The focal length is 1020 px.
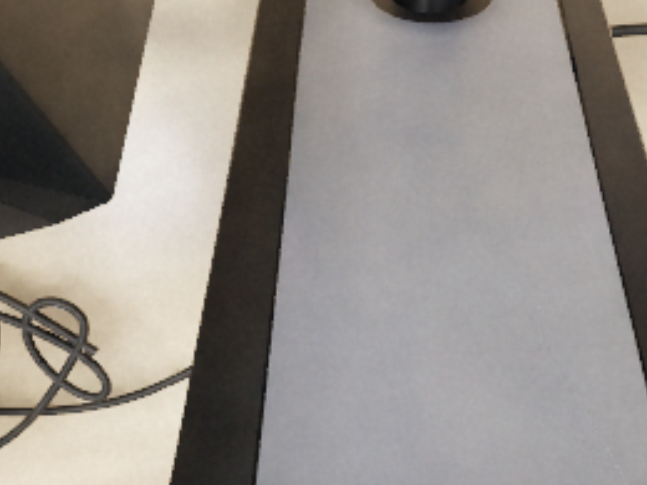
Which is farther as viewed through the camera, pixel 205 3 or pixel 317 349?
pixel 205 3

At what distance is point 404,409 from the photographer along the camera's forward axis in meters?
0.116

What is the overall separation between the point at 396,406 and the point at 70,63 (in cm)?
5.0

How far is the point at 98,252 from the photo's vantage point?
0.287 m

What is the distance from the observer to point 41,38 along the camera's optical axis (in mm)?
97

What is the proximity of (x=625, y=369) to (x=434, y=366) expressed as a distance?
0.075 ft

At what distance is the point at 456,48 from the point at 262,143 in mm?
41

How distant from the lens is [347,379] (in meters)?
0.120

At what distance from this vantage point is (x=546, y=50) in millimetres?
175

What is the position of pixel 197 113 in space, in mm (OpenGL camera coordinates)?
(-31, 32, -262)

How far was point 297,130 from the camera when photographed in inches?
6.28

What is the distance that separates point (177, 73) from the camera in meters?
0.257

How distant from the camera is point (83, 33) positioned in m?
0.108

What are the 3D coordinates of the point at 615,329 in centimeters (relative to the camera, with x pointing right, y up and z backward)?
(3.6, -1.1, -12.5)

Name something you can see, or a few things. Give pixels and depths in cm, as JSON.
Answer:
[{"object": "black cable", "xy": [643, 26], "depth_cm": 24.1}]

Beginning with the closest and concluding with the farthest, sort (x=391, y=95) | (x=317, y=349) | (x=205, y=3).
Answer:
(x=317, y=349) → (x=391, y=95) → (x=205, y=3)
